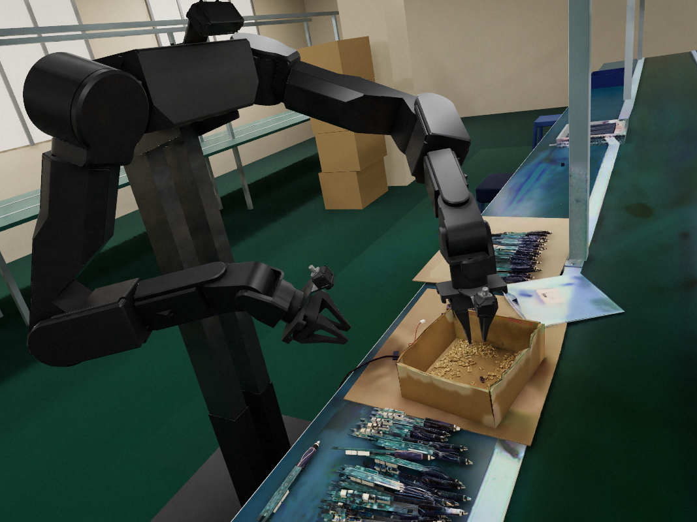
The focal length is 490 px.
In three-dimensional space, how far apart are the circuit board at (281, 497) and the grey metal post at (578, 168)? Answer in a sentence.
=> Measured point to point, the circuit board at (281, 497) and the grey metal post at (578, 168) are 36.4 inches apart.
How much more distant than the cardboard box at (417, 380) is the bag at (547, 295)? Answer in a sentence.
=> The depth of the bag at (547, 295) exceeds that of the cardboard box at (417, 380) by 9.6 inches.
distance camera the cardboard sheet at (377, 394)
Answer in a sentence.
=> The distance between the lens and the cardboard sheet at (377, 394) is 34.1 inches.
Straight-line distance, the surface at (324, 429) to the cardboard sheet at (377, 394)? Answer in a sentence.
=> The estimated distance from the cardboard sheet at (377, 394) to the surface at (324, 429) is 4.5 inches.
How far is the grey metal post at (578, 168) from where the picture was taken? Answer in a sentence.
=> The distance between the camera and the grey metal post at (578, 168) comes out to 43.9 inches.
